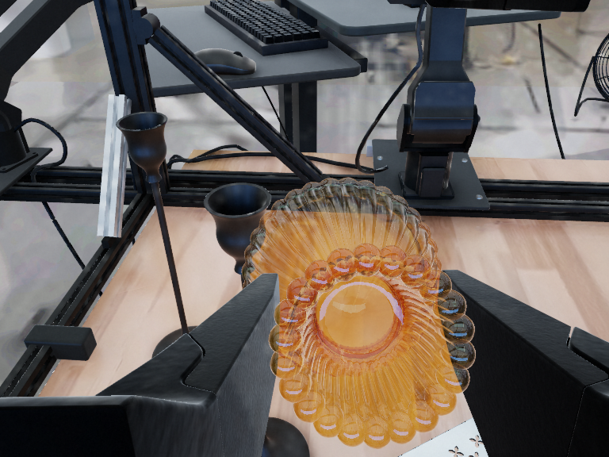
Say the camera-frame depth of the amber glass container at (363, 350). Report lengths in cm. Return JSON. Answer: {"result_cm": 11.4}
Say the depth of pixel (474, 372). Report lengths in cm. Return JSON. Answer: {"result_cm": 9.3}
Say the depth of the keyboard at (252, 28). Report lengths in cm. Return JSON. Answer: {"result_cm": 98.2}
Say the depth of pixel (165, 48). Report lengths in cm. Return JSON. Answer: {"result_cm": 56.1}
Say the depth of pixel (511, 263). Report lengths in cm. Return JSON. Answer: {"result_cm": 56.8}
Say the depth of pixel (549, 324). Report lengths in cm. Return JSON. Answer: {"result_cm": 8.0}
